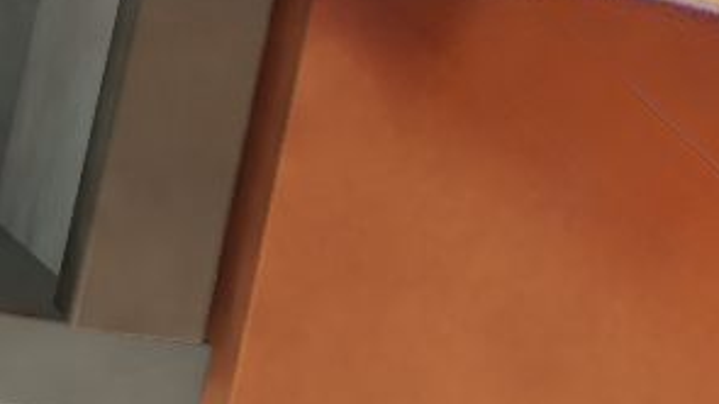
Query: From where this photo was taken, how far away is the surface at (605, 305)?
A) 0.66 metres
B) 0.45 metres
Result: B)
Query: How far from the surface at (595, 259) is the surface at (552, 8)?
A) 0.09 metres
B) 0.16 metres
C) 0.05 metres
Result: A)
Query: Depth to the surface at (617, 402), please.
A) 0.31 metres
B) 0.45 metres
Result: B)
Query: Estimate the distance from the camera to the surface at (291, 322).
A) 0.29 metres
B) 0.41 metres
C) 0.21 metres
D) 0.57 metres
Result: B)
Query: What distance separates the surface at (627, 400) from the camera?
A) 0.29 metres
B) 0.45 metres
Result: B)
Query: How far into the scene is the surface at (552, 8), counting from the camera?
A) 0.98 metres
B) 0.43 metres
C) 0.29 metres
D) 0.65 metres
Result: B)
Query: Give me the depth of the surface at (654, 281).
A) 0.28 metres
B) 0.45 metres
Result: B)
